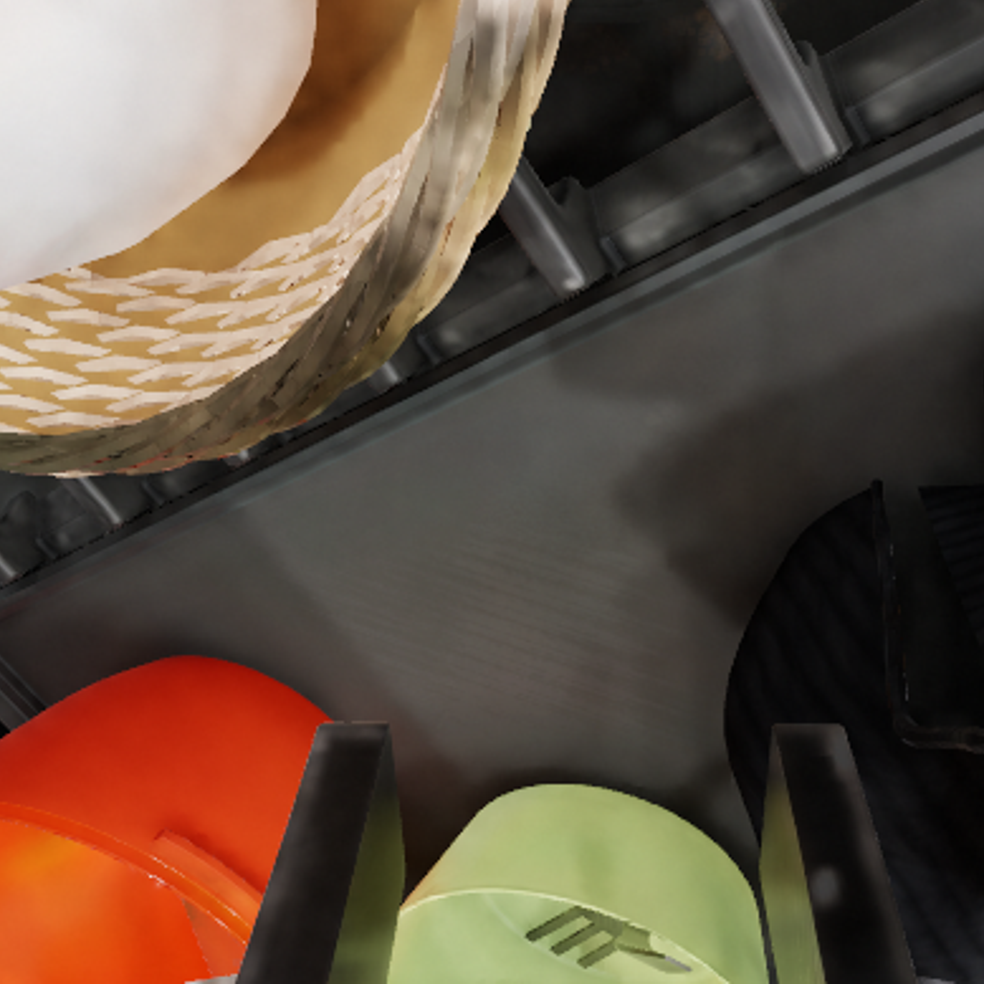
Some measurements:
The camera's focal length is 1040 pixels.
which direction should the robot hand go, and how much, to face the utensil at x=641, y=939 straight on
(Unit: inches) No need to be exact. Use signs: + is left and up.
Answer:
(-1, -7)
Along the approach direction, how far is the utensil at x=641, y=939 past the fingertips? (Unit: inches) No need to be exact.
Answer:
5
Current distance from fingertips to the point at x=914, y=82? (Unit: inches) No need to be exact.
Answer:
6
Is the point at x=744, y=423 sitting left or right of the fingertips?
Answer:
right
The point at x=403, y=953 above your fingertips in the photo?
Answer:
no
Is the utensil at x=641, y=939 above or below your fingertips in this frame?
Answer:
below
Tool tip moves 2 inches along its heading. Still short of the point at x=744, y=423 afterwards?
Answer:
yes
